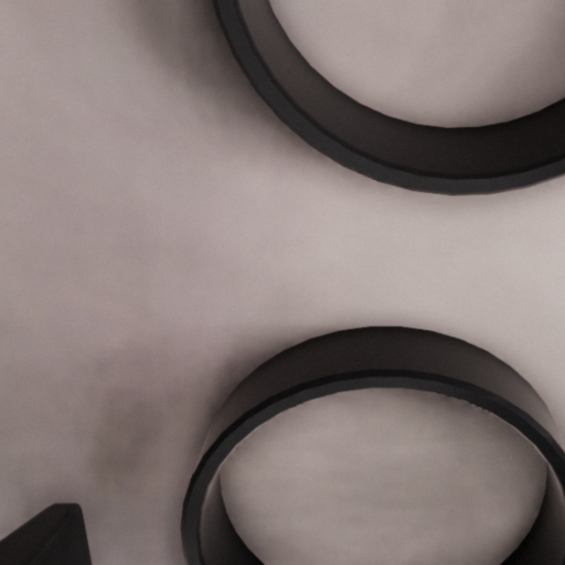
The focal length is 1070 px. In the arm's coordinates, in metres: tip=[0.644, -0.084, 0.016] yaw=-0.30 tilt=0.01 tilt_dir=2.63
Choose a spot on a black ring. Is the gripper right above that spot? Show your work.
Black ring: pixel (348, 349)
Spot straight below the gripper: (380, 482)
Offset right in the image ≈ -0.003 m
Offset up in the image ≈ 0.022 m
Image right, in the arm's axes = (cos(yaw), sin(yaw)) = (cos(-0.30), sin(-0.30)) = (0.955, -0.296)
Image up, in the arm's axes = (-sin(yaw), cos(yaw)) = (0.296, 0.955)
Move = offset right × image right + offset up × image up = -0.003 × (0.955, -0.296) + 0.022 × (0.296, 0.955) = (0.004, 0.022) m
Target = tip + move = (0.644, -0.084) + (0.004, 0.022) = (0.648, -0.062) m
Distance to move = √(0.004² + 0.022²) = 0.022 m
Lined up (within 0.02 m)? 0.022 ≥ 0.02, so no
